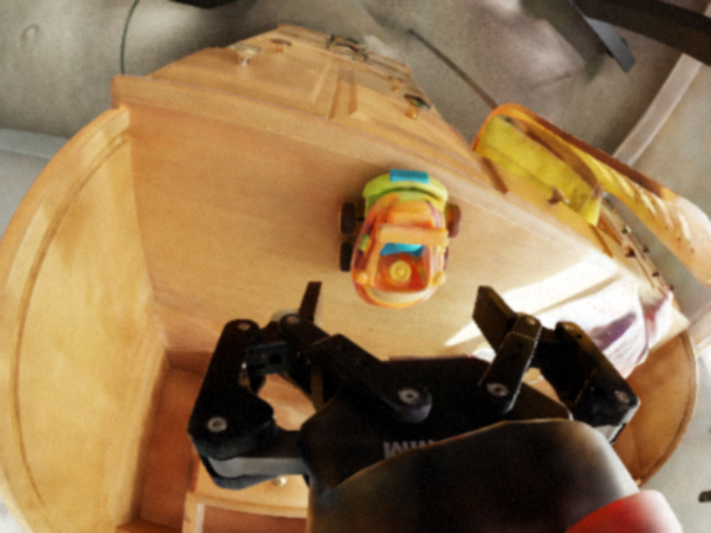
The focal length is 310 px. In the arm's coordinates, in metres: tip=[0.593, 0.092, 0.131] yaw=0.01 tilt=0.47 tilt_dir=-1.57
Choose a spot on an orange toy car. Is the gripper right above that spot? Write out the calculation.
Orange toy car: at (400, 268)
Where the gripper would land: (391, 233)
Offset right in the picture ≈ 0.011 m
Offset up in the picture ≈ -0.036 m
Picture right, in the arm's axes = (cos(yaw), sin(yaw)) = (cos(0.01), sin(0.01)) = (1.000, 0.010)
Picture up, in the arm's axes = (-sin(yaw), cos(yaw)) = (-0.010, 1.000)
Move = offset right * picture right + offset up * picture up = 0.011 * (1.000, 0.010) + (-0.036) * (-0.010, 1.000) = (0.011, -0.036) m
Target = tip + move = (0.593, 0.092) + (0.011, -0.036) = (0.604, 0.056) m
Length of the move = sqrt(0.011^2 + (-0.036)^2) = 0.038 m
Lined up (within 0.02 m)? 0.038 >= 0.02, so no
